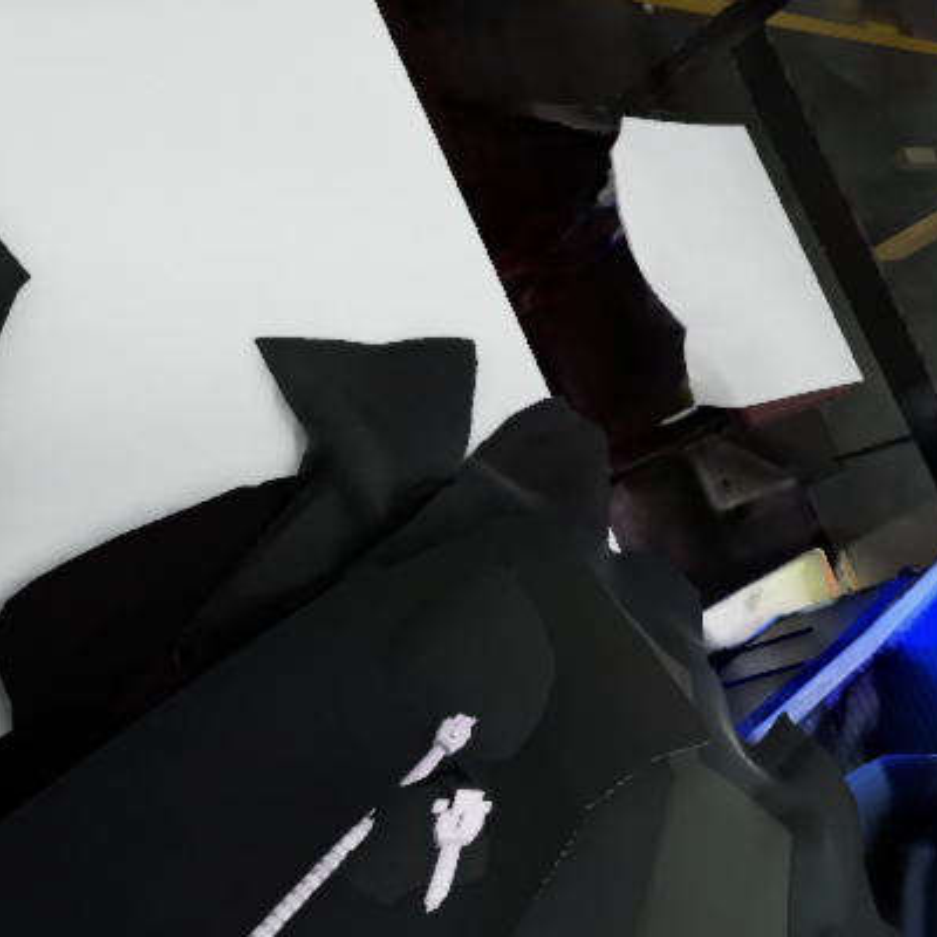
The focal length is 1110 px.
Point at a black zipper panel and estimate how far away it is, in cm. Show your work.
Pixel: (474, 640)
Edge pixels: (433, 595), (538, 723)
Size in pixels = √((538 - 433)² + (723 - 595)²) = 166 px
Real size ≈ 5.2 cm
Depth = focal length · real size / size in pixels = 1110 · 5.2 / 166 = 34.8 cm
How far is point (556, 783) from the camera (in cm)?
32.9
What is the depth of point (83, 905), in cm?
23.5
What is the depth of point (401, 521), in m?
0.39
